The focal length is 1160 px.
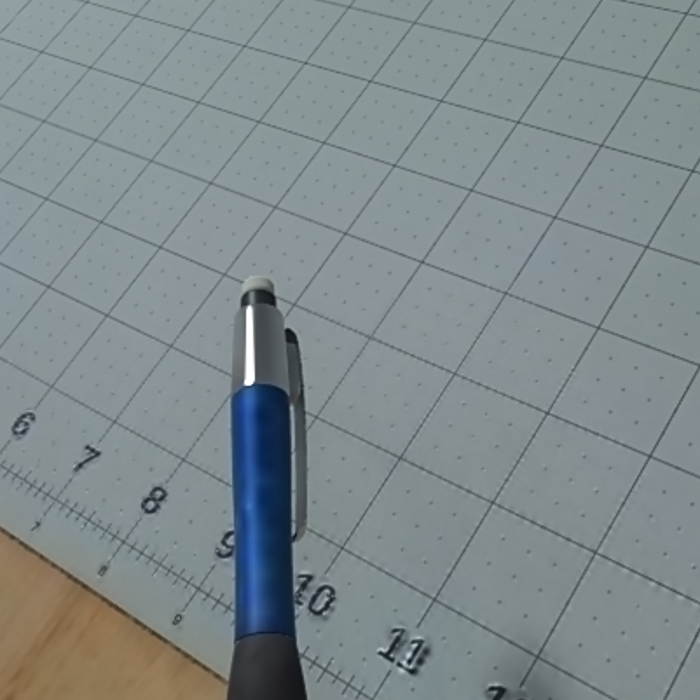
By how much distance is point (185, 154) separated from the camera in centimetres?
35.1

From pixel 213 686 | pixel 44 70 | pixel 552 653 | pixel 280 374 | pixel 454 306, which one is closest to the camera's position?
pixel 280 374

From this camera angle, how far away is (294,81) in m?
0.354

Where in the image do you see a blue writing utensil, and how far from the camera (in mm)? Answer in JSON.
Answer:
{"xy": [264, 690], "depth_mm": 169}

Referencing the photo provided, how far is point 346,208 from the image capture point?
321mm

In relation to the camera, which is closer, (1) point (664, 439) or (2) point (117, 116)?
(1) point (664, 439)

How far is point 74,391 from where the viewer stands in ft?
1.031

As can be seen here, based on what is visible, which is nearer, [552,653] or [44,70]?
[552,653]

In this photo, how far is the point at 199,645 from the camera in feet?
0.867

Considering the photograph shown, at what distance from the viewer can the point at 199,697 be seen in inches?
10.26

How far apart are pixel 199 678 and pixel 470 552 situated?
0.068 meters

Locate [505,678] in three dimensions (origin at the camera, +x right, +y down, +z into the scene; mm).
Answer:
(32, 67, 241)

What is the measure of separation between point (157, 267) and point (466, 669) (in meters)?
0.147

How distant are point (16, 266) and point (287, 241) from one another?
0.088 meters

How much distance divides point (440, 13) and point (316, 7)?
4.3 cm

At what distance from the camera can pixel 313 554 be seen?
268 millimetres

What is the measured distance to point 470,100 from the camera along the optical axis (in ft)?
1.078

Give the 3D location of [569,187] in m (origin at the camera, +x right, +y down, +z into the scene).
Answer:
(0.057, -0.042, 0.302)
